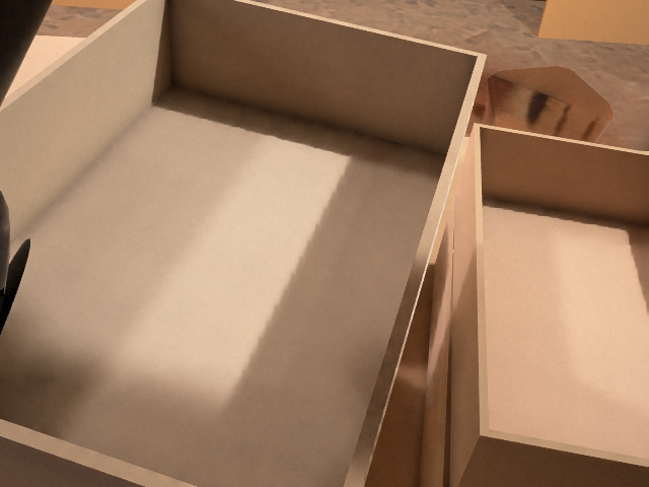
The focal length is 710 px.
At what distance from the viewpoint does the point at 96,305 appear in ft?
1.23

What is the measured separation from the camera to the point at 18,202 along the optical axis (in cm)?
40.0

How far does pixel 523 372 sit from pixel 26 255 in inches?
18.41

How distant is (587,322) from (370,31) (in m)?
0.31

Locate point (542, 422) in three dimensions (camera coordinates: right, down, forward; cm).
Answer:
(16.0, 13.2, 52.5)

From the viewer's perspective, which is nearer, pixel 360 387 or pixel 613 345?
pixel 360 387

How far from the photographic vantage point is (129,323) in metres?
0.37

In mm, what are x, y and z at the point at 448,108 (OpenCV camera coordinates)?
(86, -94, 496)

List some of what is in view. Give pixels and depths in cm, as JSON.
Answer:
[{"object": "beige box", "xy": [436, 380], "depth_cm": 61.0}]

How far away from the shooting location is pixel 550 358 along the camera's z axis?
573 millimetres

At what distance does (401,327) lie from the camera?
28.0 cm

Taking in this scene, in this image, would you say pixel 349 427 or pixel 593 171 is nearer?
pixel 349 427

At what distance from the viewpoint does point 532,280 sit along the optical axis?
64.1 centimetres

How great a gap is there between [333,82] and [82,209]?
0.642ft

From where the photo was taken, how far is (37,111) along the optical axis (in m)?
0.39

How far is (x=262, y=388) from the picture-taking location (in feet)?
1.14

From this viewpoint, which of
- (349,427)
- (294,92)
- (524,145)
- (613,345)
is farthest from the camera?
(524,145)

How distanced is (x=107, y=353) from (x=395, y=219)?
0.20m
